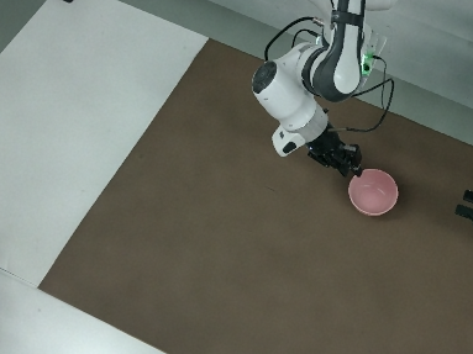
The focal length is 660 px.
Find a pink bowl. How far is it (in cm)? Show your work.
Position in the image: (380, 191)
Opposite edges: (349, 192), (397, 192)
Size in the image = 397 - 349 = 48 px
Actual size ≈ 11.8 cm
Depth = focal length * actual size / size in the image = 660 * 11.8 / 48 = 162.3 cm
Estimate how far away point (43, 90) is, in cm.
174.9
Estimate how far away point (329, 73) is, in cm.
126.7
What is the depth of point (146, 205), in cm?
161.5
